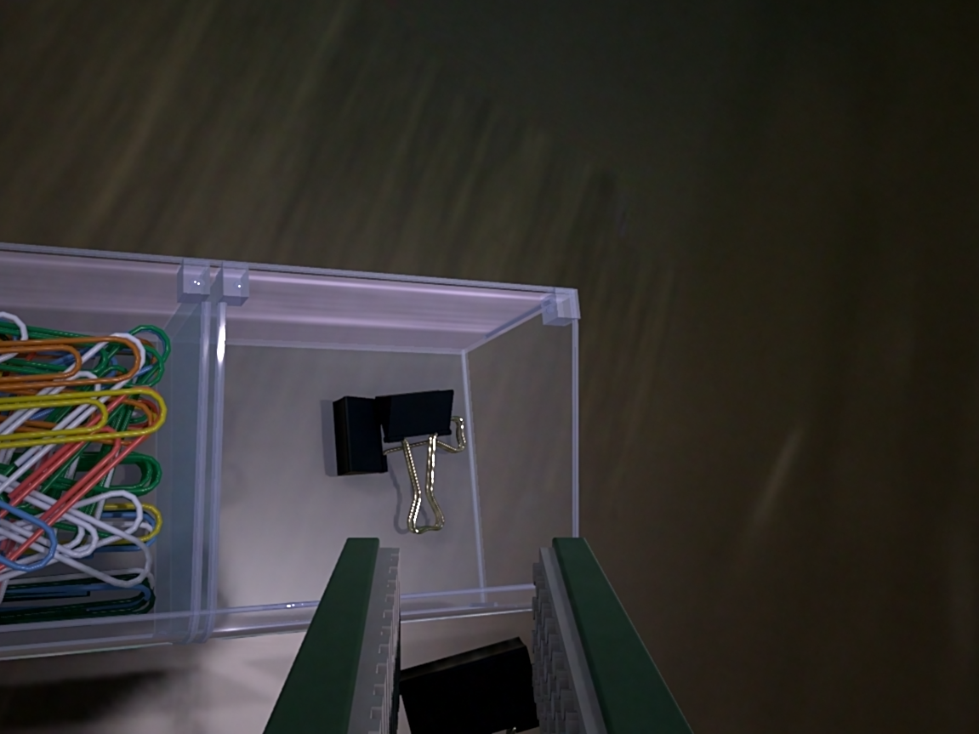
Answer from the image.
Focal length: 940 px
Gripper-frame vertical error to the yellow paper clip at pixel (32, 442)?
1.1 cm up

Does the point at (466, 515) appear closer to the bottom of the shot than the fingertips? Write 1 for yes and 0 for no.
0

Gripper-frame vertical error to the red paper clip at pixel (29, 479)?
0.4 cm up

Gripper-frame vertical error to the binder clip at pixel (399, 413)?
0.3 cm up

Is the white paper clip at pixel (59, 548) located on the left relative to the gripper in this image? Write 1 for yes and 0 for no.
1

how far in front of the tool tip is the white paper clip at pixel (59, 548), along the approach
4.9 cm

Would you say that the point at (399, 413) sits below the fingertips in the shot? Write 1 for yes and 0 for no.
0

